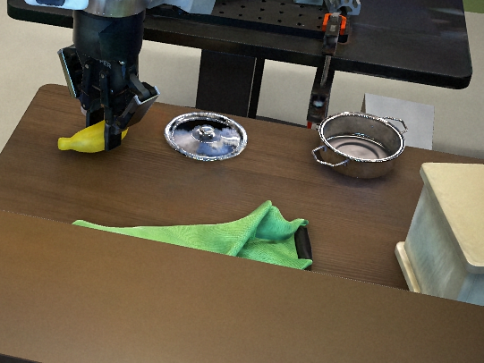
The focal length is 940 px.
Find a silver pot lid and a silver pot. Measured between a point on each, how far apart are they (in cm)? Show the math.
Silver pot lid: at (189, 138), depth ≈ 110.6 cm
Silver pot: at (355, 156), depth ≈ 110.2 cm
Gap across the image ≈ 19.6 cm
Depth gap = 110.6 - 110.2 = 0.4 cm
Straight-line distance = √(gap across the image² + depth gap²) = √(19.6² + 0.4²) = 19.6 cm
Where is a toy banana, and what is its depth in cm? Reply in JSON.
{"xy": [84, 143], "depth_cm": 105.7}
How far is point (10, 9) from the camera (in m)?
1.236
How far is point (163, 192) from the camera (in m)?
1.028
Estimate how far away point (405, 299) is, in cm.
73.4
